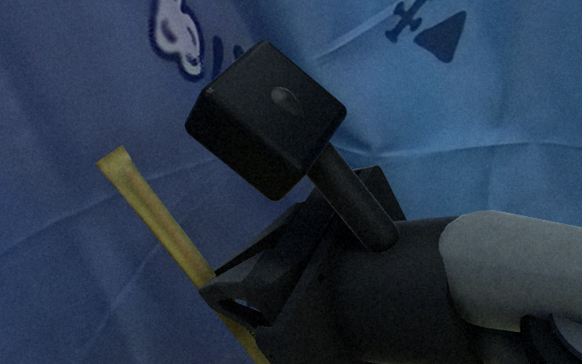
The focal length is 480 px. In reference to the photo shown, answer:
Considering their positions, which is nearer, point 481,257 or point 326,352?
point 481,257

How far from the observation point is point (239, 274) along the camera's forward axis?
0.206 meters

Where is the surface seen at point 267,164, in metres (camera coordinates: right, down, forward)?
(-0.007, -0.005, 0.149)

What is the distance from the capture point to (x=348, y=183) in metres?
0.164

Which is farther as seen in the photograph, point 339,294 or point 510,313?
point 339,294

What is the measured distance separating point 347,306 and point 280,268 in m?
0.031

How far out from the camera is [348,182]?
0.539 ft

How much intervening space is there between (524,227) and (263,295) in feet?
0.323

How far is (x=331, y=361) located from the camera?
0.174m

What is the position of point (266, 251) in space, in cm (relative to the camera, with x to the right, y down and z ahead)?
(-1.1, 2.9, 20.1)

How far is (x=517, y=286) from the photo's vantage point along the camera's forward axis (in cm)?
12.7

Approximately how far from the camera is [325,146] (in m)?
0.160

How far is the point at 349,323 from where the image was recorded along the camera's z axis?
17.5 cm

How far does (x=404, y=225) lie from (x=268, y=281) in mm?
56

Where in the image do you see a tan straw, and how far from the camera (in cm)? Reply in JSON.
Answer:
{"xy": [166, 234], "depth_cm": 24.2}

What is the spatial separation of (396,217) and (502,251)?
9.5 centimetres

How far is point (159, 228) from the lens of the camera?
9.44 inches
